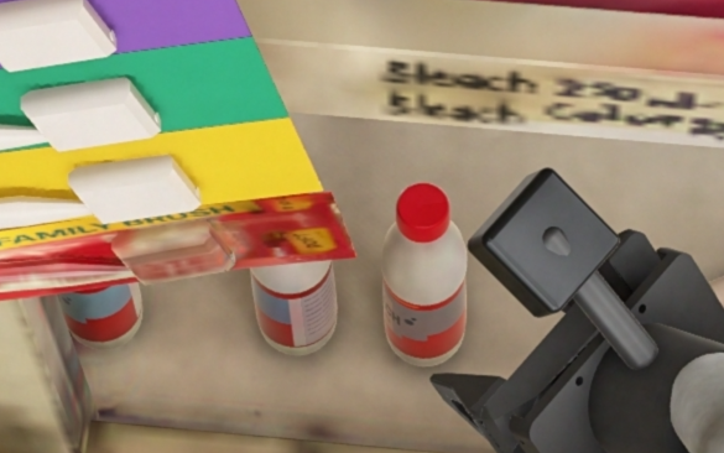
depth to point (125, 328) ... 1.38 m
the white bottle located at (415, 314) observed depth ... 1.33 m
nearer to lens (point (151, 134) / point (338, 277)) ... point (151, 134)
